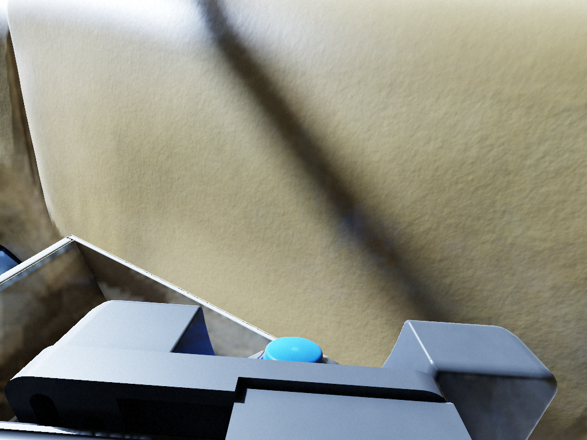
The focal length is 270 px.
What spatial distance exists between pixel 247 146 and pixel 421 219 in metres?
0.117

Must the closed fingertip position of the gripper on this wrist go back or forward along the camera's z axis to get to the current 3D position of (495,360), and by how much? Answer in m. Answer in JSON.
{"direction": "back", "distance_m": 0.106}

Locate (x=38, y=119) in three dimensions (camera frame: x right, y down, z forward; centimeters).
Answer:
(-27.7, -10.9, 28.9)

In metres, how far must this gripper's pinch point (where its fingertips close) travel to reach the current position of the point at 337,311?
0.047

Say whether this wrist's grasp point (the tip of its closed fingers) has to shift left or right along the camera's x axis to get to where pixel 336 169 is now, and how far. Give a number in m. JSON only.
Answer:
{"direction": "right", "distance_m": 0.027}

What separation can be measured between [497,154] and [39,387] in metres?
0.168

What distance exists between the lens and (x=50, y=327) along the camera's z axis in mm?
201

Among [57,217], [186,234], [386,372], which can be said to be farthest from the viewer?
[57,217]

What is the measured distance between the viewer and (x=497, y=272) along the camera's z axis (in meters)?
0.139

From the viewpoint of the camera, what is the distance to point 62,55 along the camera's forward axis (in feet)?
0.789

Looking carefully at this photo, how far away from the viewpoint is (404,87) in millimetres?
135

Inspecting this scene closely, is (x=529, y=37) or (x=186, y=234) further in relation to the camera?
(x=186, y=234)

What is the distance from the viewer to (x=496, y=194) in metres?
0.131

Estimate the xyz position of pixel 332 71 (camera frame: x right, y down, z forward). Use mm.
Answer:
(22, -82, 147)

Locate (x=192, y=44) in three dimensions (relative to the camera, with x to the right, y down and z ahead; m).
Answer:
(-0.068, -0.118, 0.179)

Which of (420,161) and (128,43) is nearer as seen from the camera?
(420,161)

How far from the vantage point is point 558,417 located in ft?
0.482

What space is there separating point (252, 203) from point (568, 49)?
174 mm

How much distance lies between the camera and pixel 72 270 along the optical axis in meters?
0.201

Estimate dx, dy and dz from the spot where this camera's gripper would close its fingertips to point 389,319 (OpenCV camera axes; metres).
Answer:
(0.061, -0.015, 0.018)

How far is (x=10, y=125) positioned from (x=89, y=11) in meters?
0.218

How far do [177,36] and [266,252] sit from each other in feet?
0.533

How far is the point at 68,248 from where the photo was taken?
19.2cm

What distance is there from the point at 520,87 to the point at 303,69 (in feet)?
0.346

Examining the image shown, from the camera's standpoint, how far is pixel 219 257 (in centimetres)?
21.5

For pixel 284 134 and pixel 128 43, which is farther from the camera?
pixel 128 43

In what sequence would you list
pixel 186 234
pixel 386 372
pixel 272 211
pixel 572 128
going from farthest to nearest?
pixel 186 234
pixel 272 211
pixel 572 128
pixel 386 372
